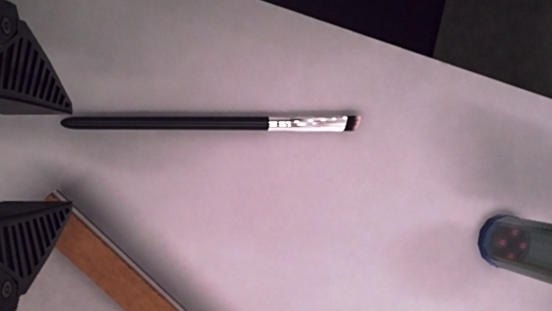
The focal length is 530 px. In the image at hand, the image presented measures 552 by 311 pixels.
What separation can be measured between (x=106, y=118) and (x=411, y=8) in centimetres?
51.2

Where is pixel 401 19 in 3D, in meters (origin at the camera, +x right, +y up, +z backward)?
(0.153, 0.166, -0.659)

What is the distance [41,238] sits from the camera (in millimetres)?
171

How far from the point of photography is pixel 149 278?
0.25m

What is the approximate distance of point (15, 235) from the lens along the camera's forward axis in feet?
0.51

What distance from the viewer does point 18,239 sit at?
156 millimetres

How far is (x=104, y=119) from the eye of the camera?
0.799 feet

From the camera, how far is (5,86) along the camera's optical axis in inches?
5.91

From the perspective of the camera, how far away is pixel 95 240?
225 mm

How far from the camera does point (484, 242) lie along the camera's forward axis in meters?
0.30

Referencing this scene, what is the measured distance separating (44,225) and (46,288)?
0.221ft

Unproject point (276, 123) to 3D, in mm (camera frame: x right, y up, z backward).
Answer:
(0, 16, -266)

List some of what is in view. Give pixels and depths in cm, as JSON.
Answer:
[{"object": "black makeup brush", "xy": [299, 125], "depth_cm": 27.0}]
